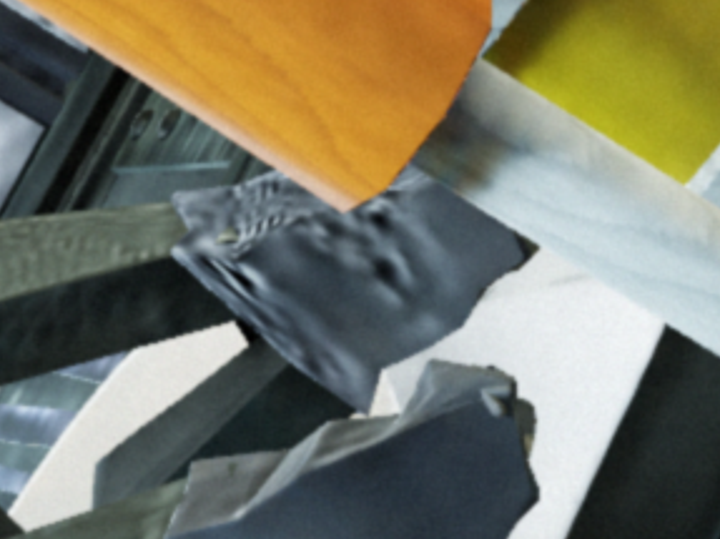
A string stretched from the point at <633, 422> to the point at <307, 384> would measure 137mm.
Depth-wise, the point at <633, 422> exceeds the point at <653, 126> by 182mm.
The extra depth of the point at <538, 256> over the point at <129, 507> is 243mm.
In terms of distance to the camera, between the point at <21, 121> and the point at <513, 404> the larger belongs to the point at <21, 121>.
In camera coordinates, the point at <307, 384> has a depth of 425mm.
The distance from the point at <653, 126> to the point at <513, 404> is 28mm.
